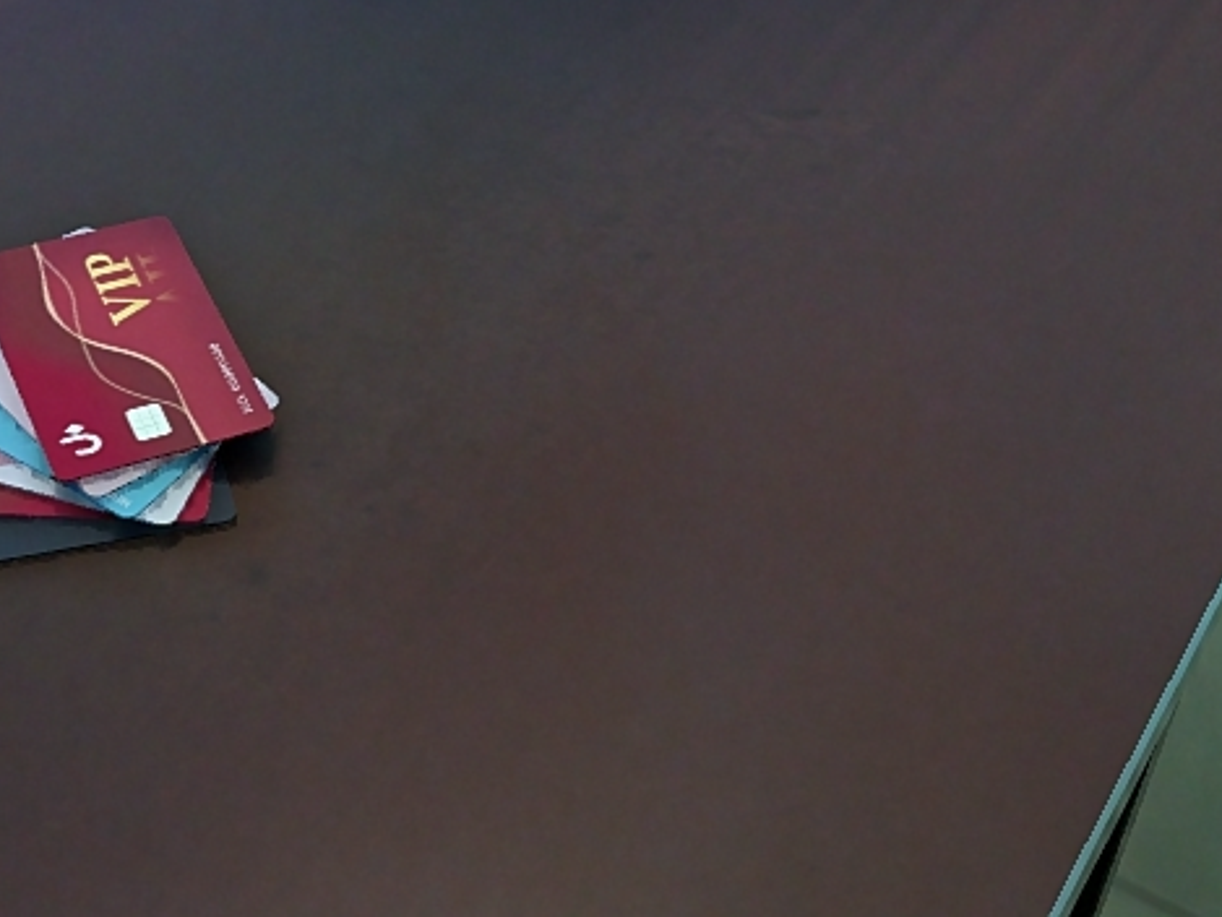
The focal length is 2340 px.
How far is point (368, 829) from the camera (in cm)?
48.8
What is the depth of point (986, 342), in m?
0.62
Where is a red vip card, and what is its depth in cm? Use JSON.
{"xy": [89, 389], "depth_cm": 56.3}
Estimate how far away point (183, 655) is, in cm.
52.2
